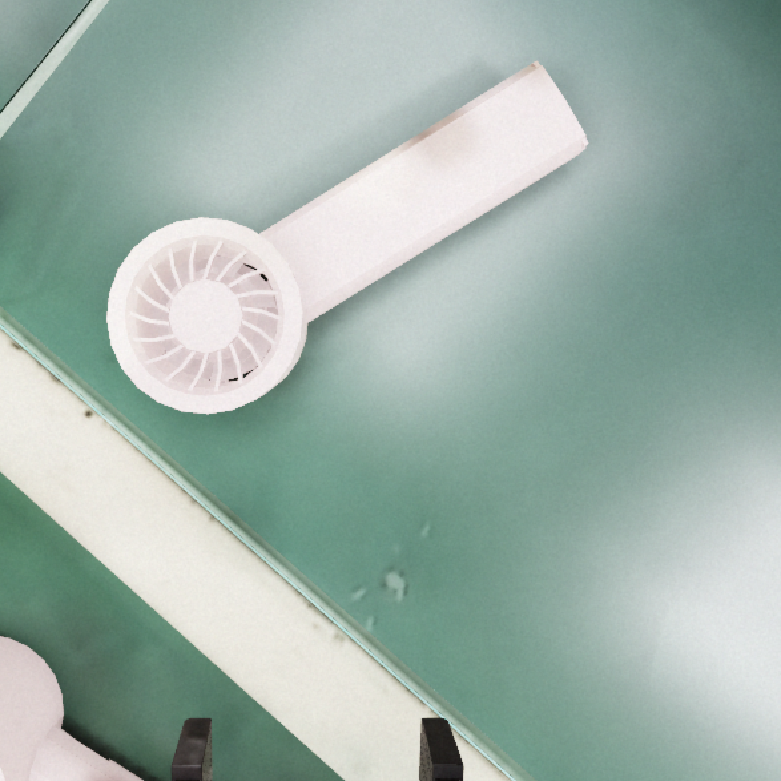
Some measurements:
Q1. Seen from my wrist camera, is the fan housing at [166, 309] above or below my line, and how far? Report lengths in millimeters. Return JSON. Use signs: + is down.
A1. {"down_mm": -115}

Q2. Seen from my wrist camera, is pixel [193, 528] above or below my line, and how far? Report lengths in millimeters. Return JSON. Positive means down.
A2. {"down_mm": -27}

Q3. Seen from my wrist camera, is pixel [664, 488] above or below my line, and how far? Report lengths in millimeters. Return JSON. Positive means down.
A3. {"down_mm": -46}

